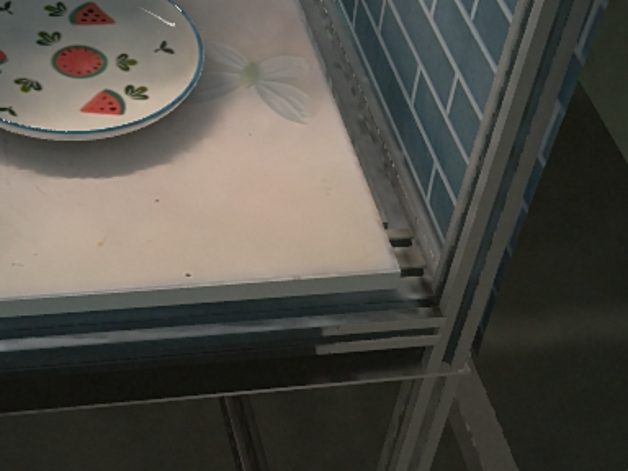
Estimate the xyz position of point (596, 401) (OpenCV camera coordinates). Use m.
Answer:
(0.380, 0.224, 1.985)

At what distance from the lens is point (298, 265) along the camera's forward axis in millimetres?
996

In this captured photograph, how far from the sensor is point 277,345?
996 millimetres

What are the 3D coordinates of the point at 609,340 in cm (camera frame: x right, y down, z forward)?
(41.4, 14.9, 207.2)

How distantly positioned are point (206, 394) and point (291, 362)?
2.76 inches

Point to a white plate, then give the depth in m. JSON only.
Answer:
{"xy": [85, 53], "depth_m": 1.117}

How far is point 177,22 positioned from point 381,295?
293 millimetres

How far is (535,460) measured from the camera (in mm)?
1894

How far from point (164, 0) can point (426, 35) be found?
0.707 ft

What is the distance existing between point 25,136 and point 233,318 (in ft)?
0.688

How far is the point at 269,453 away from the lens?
1836mm

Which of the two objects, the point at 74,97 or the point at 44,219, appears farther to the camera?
the point at 74,97

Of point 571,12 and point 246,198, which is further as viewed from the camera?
point 246,198

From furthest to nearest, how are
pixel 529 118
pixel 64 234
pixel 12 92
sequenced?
1. pixel 12 92
2. pixel 64 234
3. pixel 529 118

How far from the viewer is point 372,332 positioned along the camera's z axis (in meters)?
1.015

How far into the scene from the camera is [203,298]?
38.47 inches

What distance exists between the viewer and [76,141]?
1.056m

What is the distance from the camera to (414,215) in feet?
3.692
